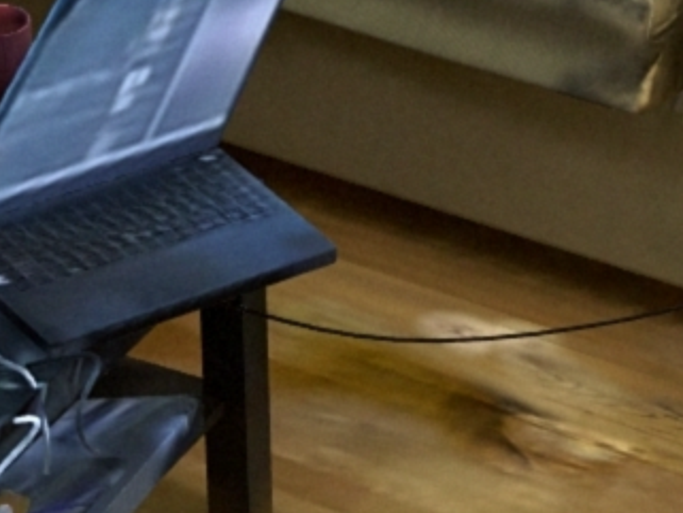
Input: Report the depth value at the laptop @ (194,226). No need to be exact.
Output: roughly 347 centimeters
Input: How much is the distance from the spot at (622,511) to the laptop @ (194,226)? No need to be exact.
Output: roughly 65 centimeters
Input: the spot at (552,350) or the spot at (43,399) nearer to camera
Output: the spot at (43,399)
